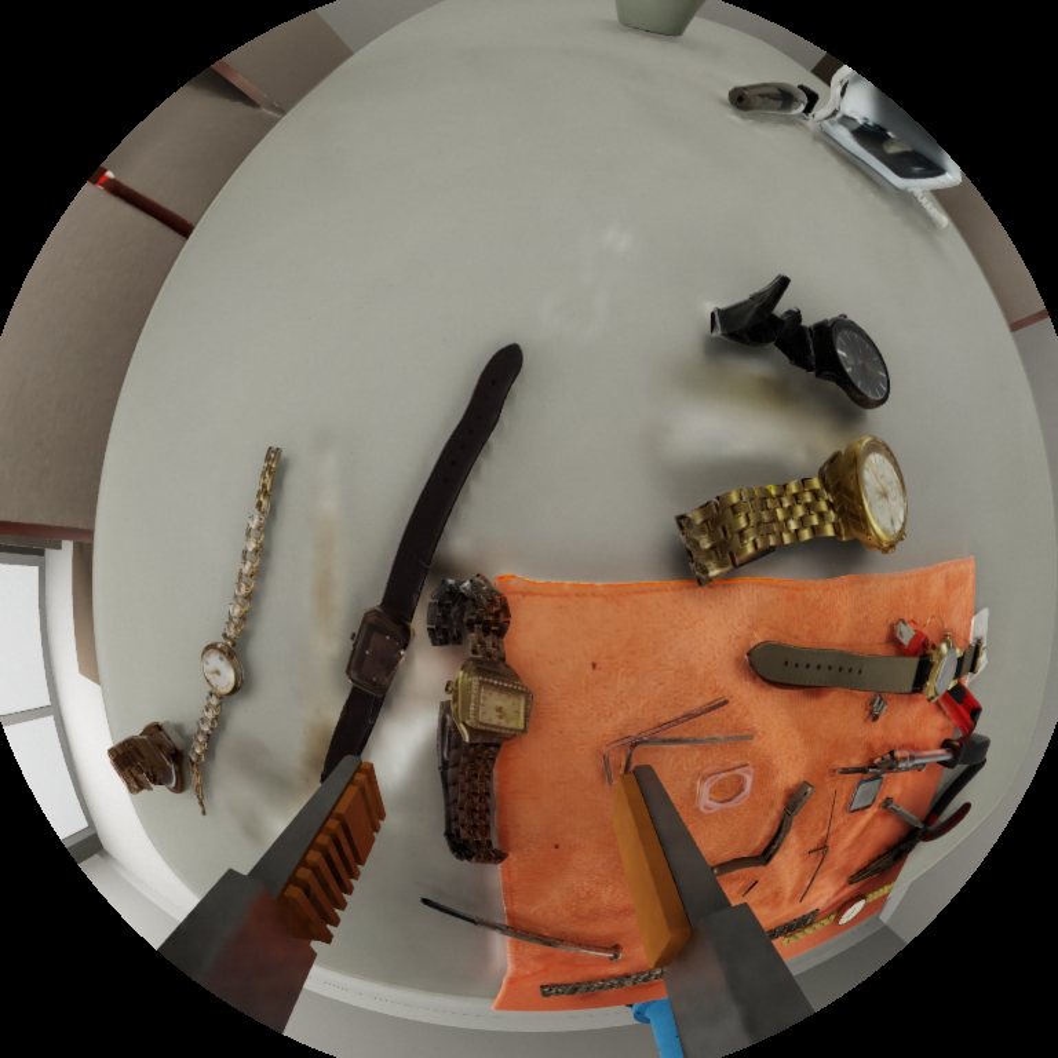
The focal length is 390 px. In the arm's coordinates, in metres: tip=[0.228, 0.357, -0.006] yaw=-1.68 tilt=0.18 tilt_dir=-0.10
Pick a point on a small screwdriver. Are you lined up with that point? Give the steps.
Small screwdriver: at (604, 951)
Spot straight below the gripper: (506, 721)
Offset right in the picture ≈ 0.042 m
Offset up in the picture ≈ -0.135 m
Picture right, in the arm's axes = (cos(yaw), sin(yaw)) = (cos(-1.68), sin(-1.68)) = (-0.109, -0.994)
Picture up, in the arm's axes = (-sin(yaw), cos(yaw)) = (0.994, -0.109)
Move = offset right × picture right + offset up × picture up = 0.042 × (-0.109, -0.994) + (-0.135) × (0.994, -0.109) = (-0.139, -0.027) m
Target = tip + move = (0.228, 0.357) + (-0.139, -0.027) = (0.089, 0.330) m
Length of the move = √((-0.139)² + (-0.027)²) = 0.142 m
Lined up (within 0.02 m)? 0.142 ≥ 0.02, so no
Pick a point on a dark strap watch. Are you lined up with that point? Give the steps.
Dark strap watch: at (382, 637)
Spot straight below the gripper: (506, 721)
Offset right in the picture ≈ -0.041 m
Offset up in the picture ≈ 0.025 m
Picture right, in the arm's axes = (cos(yaw), sin(yaw)) = (cos(-1.68), sin(-1.68)) = (-0.109, -0.994)
Picture up, in the arm's axes = (-sin(yaw), cos(yaw)) = (0.994, -0.109)
Move = offset right × picture right + offset up × picture up = -0.041 × (-0.109, -0.994) + 0.025 × (0.994, -0.109) = (0.029, 0.038) m
Target = tip + move = (0.228, 0.357) + (0.029, 0.038) = (0.257, 0.395) m
Length of the move = √(0.029² + 0.038²) = 0.048 m
Lined up (within 0.02 m)? 0.048 ≥ 0.02, so no
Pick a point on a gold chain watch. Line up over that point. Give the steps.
Gold chain watch: at (227, 679)
Spot straight below the gripper: (506, 721)
Offset right in the picture ≈ -0.115 m
Offset up in the picture ≈ -0.001 m
Picture right, in the arm's axes = (cos(yaw), sin(yaw)) = (cos(-1.68), sin(-1.68)) = (-0.109, -0.994)
Picture up, in the arm's axes = (-sin(yaw), cos(yaw)) = (0.994, -0.109)
Move = offset right × picture right + offset up × picture up = -0.115 × (-0.109, -0.994) + (-0.001) × (0.994, -0.109) = (0.012, 0.114) m
Target = tip + move = (0.228, 0.357) + (0.012, 0.114) = (0.240, 0.471) m
Length of the move = √(0.012² + 0.114²) = 0.115 m
Already lined up (within 0.02 m)? 0.115 ≥ 0.02, so no
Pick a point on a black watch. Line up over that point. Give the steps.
Black watch: at (831, 357)
Spot straight below the gripper: (506, 721)
Offset right in the picture ≈ 0.133 m
Offset up in the picture ≈ 0.132 m
Picture right, in the arm's axes = (cos(yaw), sin(yaw)) = (cos(-1.68), sin(-1.68)) = (-0.109, -0.994)
Picture up, in the arm's axes = (-sin(yaw), cos(yaw)) = (0.994, -0.109)
Move = offset right × picture right + offset up × picture up = 0.133 × (-0.109, -0.994) + 0.132 × (0.994, -0.109) = (0.117, -0.147) m
Target = tip + move = (0.228, 0.357) + (0.117, -0.147) = (0.345, 0.210) m
Length of the move = √(0.117² + (-0.147)²) = 0.188 m
Already lined up (within 0.02 m)? 0.188 ≥ 0.02, so no
